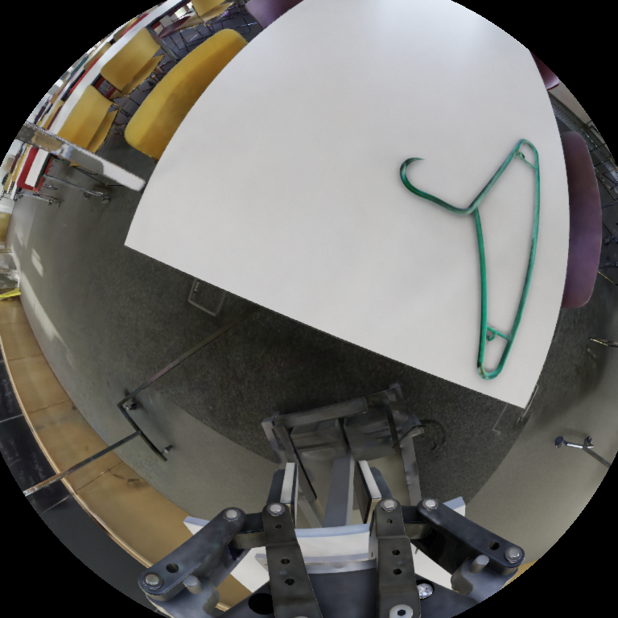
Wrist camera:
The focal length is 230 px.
> How far does the green hanger at x=442, y=203 lie from the point of view of this shot?
24.1 cm
> Not the pixel distance, the real one: how far is the point at x=267, y=154 from the green hanger at x=442, y=203?
25.0 cm
> Distance from the point at x=126, y=273 to the point at x=200, y=397?
96.3 cm
> In this picture, how far from the camera is the point at x=200, y=397?
114.4 cm
> For this image, determine the depth of the point at x=182, y=138.
31.2 cm
> What's the depth to the point at x=436, y=265?
25.4 cm
> what is distance of the point at x=267, y=154 to the camera
28.5 cm
> Seen from the camera, which is farther off, the point at x=490, y=137 or the point at x=126, y=273?
the point at x=126, y=273
